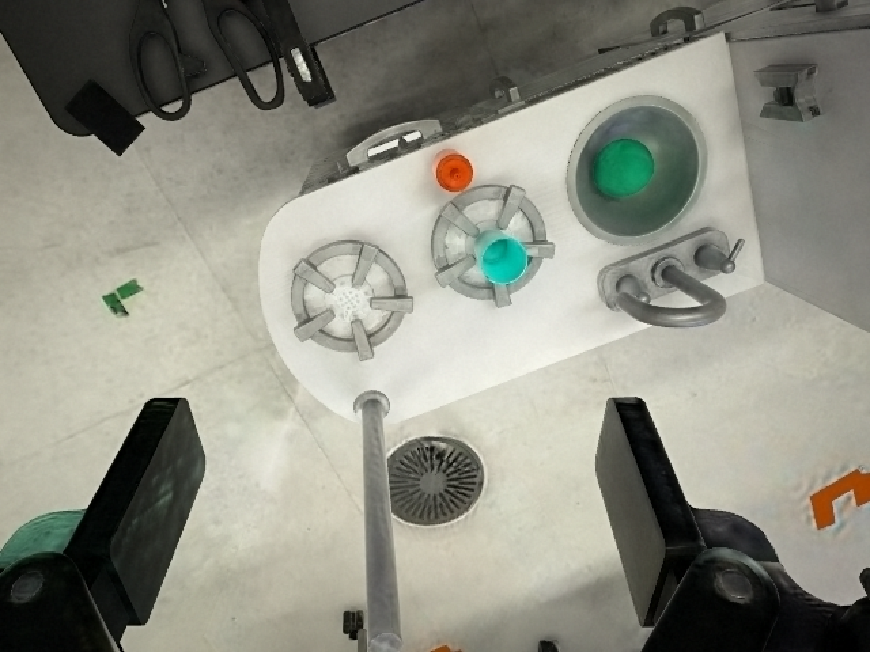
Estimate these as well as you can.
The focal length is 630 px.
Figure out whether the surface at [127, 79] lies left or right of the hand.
left

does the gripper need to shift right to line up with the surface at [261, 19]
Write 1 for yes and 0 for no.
0

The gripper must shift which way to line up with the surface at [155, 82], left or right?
left

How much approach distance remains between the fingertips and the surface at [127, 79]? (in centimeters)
29.9

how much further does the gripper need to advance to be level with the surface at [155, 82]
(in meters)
0.301

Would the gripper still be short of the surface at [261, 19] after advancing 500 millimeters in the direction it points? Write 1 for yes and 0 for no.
0

